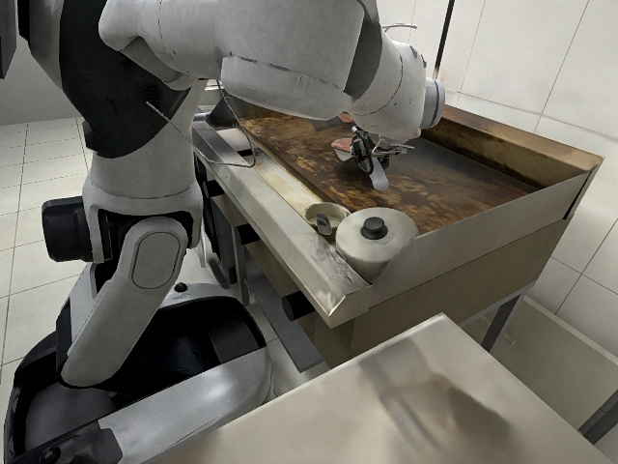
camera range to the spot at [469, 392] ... 39.8 cm
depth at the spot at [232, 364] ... 104.0 cm
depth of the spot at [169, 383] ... 105.9 cm
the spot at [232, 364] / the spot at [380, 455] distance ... 78.2 cm
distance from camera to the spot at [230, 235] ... 159.7 cm
